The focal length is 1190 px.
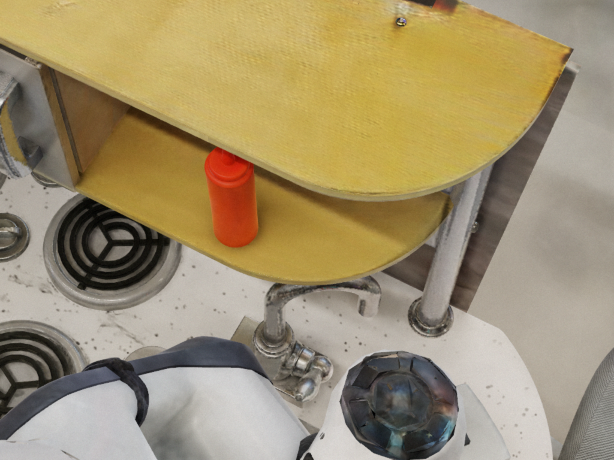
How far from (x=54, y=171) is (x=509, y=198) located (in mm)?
357

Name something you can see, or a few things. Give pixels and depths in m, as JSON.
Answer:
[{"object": "red bottle", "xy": [228, 197], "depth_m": 0.837}, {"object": "tap lever", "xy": [307, 386], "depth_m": 1.020}]

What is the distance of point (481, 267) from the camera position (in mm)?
1058

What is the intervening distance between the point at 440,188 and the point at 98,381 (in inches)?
10.07

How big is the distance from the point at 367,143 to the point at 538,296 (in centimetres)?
108.8

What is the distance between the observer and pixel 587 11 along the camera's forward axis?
79.40 inches

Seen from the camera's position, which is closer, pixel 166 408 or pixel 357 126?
pixel 166 408

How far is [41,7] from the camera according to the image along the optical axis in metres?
0.781

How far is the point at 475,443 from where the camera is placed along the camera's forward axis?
80.7cm

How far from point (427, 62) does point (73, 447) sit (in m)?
0.384

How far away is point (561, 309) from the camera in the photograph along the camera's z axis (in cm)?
176.4

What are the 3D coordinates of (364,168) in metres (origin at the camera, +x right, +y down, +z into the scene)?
(0.035, -0.038, 0.732)

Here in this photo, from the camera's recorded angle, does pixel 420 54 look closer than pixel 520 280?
Yes

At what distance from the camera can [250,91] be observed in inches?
29.73

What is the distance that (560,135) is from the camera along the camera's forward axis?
1.902 m

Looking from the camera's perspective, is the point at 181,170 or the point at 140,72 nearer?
the point at 140,72

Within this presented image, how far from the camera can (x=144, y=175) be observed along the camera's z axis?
92.6 cm

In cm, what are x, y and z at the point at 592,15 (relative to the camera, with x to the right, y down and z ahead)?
(48.4, -36.5, 201.4)
